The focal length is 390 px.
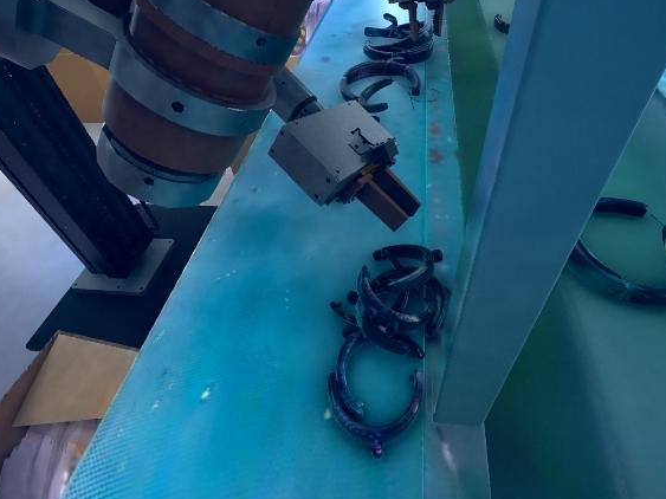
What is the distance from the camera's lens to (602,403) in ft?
1.165

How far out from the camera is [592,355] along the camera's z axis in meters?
0.384

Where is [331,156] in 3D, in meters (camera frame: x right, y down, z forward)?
(0.000, -0.098, 0.406)

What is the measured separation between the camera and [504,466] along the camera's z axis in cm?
33.4

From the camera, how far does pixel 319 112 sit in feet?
1.439

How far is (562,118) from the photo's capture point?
131 millimetres

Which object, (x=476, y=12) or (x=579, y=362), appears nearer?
(x=579, y=362)

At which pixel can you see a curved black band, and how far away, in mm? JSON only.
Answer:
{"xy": [419, 250], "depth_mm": 455}

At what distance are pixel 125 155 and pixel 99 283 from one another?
36.63 inches

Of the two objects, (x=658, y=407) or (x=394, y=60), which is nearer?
(x=658, y=407)

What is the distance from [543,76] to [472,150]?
0.537m

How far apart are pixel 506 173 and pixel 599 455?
31.1 cm

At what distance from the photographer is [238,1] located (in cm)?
14.6

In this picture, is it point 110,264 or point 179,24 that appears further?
point 110,264

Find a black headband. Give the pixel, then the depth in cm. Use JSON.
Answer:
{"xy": [362, 101], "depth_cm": 71.7}

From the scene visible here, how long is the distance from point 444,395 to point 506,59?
256 millimetres

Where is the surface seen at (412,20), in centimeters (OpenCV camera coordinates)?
(15.5, -44.6, 72.3)

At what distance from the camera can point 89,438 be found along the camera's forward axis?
602 mm

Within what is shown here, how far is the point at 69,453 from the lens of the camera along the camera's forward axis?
23.12 inches
